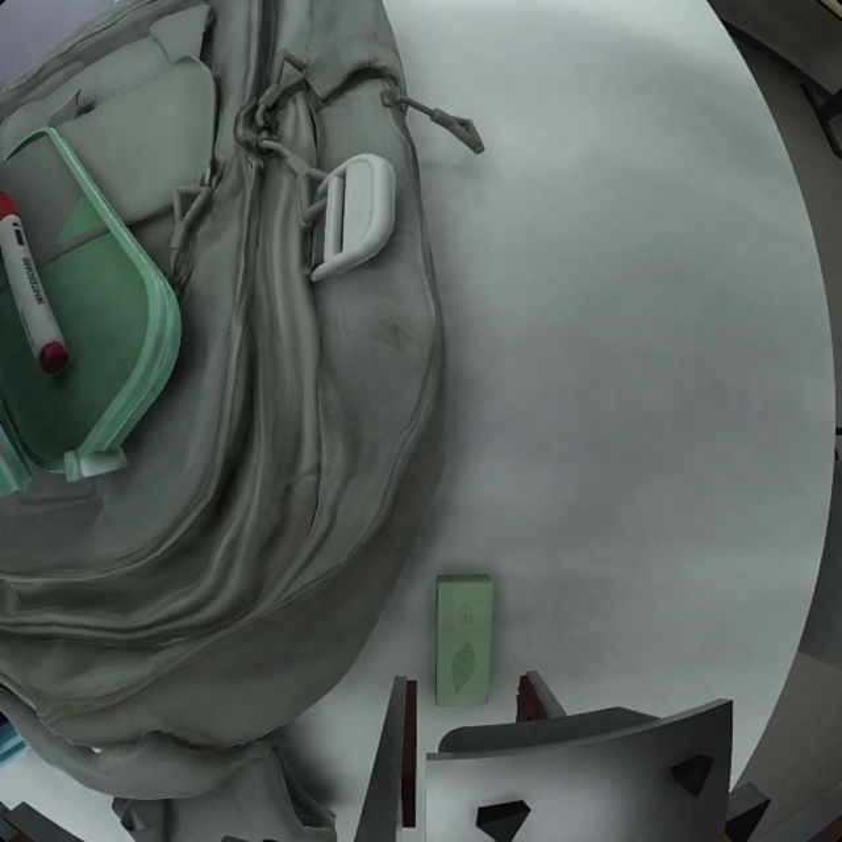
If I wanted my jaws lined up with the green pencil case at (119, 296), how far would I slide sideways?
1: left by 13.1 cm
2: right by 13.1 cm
1
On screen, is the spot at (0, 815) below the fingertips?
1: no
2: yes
2
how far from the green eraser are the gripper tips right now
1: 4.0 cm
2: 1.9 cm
1
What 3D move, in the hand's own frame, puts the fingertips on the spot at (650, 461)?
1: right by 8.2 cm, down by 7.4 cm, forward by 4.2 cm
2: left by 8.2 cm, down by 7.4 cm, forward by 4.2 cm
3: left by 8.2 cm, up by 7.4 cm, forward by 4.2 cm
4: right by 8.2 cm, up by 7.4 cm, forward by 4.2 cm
4
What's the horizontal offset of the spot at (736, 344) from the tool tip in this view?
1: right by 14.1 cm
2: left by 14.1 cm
1
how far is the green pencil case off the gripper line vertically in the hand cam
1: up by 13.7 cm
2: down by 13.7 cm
1
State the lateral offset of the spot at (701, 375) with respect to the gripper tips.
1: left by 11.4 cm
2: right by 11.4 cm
2
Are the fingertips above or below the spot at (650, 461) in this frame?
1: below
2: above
1
